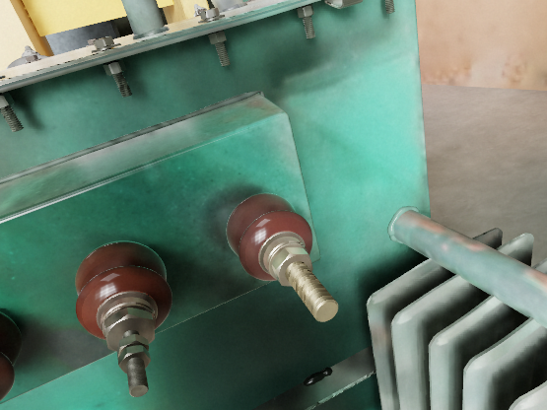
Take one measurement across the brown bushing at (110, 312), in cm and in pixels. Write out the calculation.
Actual size ≈ 6.5 cm
Edges: (76, 303), (158, 326)
Size in the image = √((158 − 76)² + (326 − 303)²) = 85 px
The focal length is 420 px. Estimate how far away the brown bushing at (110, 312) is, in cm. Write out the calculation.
Distance from the camera = focal length × actual size / size in the image = 420 × 6.5 / 85 = 32.1 cm
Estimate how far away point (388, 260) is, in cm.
62.6
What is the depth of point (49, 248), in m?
0.342
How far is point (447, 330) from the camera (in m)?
0.445
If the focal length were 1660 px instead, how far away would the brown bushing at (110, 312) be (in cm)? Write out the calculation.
Distance from the camera = focal length × actual size / size in the image = 1660 × 6.5 / 85 = 126.9 cm
